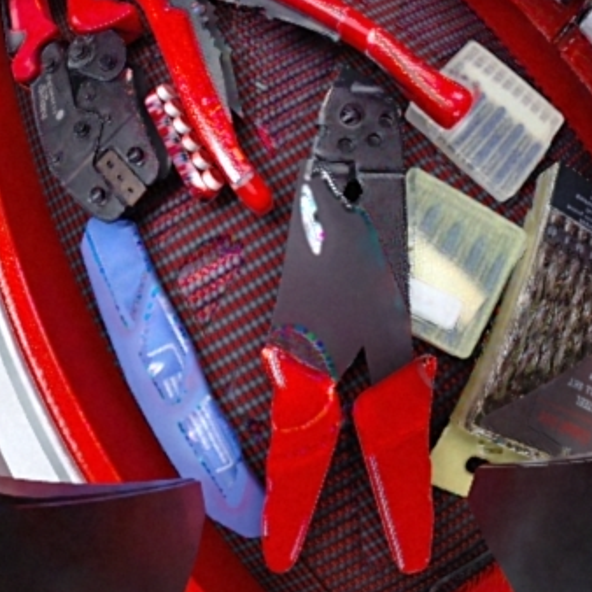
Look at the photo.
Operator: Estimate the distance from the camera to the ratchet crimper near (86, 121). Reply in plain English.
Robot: From the viewpoint of this photo, the ratchet crimper near (86, 121) is 5.3 inches away.
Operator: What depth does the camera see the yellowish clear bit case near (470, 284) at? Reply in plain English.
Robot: The depth at the yellowish clear bit case near (470, 284) is 5.2 inches.
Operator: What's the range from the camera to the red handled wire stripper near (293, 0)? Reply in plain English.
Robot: The distance from the camera to the red handled wire stripper near (293, 0) is 5.2 inches.
